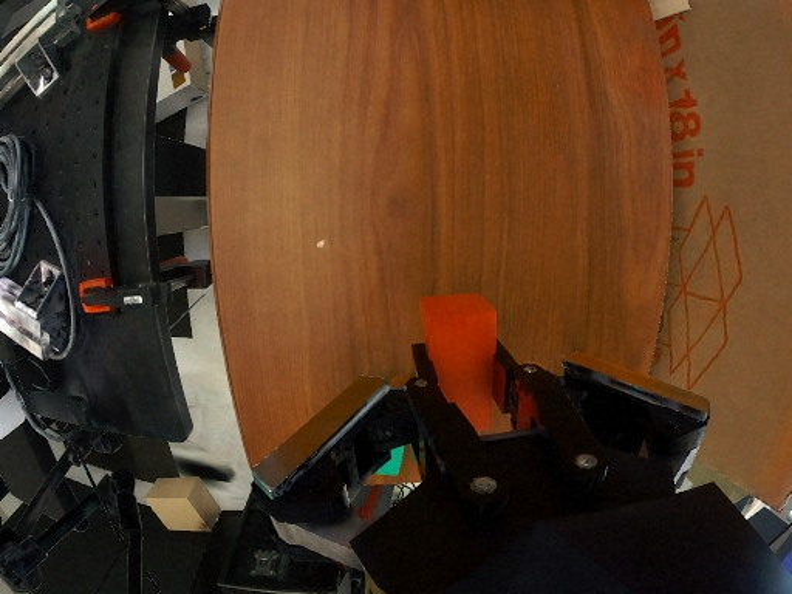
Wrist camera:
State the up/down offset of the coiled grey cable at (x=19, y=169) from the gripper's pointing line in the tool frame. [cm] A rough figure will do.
14 up

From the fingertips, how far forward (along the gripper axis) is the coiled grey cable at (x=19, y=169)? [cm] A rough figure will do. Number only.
6

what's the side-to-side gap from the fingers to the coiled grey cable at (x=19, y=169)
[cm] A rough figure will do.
37 to the left

